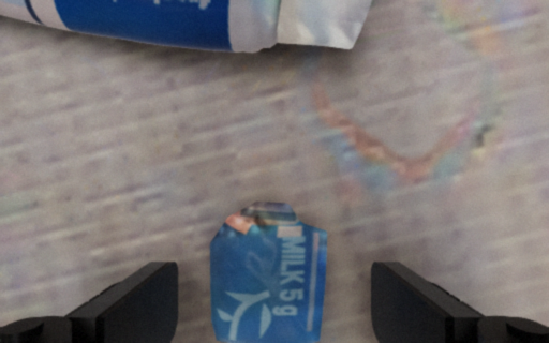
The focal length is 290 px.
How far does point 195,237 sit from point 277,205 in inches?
1.21

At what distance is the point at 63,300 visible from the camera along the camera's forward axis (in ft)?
0.33

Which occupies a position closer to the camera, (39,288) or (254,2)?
(254,2)

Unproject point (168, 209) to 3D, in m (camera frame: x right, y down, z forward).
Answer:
(-0.037, 0.013, 0.101)

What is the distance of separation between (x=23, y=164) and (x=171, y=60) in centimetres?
6.4

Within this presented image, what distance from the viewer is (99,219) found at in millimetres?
102

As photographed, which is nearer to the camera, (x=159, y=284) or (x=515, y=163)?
(x=159, y=284)

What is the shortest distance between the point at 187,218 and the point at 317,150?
5.2cm

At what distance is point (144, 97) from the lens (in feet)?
0.34

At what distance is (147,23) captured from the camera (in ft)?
0.27

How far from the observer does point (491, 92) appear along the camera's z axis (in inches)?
3.97

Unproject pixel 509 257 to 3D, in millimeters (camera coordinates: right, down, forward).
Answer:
(82, 30, 100)

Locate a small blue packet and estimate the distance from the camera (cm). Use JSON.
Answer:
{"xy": [270, 302], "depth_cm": 9.3}

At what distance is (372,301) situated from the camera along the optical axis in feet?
0.28

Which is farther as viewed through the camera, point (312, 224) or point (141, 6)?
point (312, 224)

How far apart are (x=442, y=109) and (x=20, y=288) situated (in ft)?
0.53

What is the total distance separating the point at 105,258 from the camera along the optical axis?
101 millimetres

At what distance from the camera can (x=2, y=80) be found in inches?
4.04
